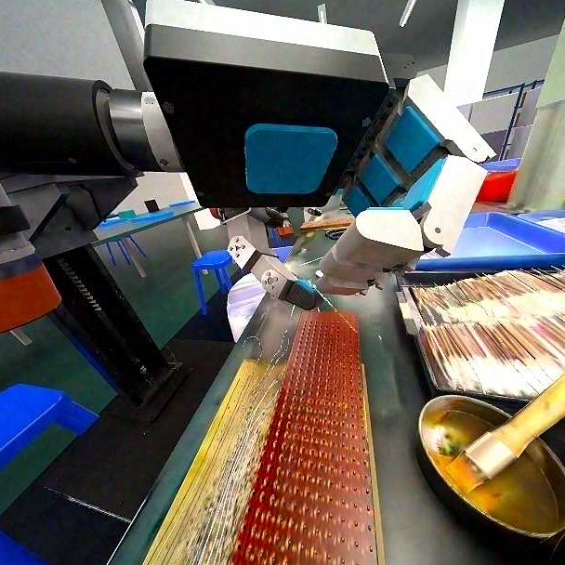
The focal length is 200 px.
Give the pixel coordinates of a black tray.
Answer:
(409, 321)

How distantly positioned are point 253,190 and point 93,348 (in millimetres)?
614

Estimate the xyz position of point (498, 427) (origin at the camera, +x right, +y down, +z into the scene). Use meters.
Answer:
(0.143, 0.097, 0.130)

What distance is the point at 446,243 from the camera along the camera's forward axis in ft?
0.289

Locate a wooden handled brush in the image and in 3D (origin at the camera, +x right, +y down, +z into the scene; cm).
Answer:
(529, 420), at (15.9, 8.9, 12.6)

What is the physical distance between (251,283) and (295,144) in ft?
4.359

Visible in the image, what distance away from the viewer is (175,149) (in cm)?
12.3

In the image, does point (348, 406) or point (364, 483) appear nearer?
point (364, 483)

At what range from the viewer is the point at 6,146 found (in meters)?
0.109

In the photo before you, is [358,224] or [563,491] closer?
[358,224]

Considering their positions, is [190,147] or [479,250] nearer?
[190,147]

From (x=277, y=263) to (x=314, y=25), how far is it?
0.143 m

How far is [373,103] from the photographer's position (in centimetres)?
10.8

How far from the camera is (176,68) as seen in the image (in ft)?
0.285

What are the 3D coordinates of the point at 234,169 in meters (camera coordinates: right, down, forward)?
(-0.032, -0.077, 0.141)

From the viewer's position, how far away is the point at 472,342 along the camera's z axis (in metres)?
0.200

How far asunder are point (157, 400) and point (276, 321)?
0.626 metres

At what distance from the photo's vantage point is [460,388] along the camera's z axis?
0.165 m

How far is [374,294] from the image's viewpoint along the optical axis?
0.332 metres

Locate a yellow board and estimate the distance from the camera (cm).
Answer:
(226, 554), 11.9 cm

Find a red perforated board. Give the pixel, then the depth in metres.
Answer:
(333, 460), 0.139 metres
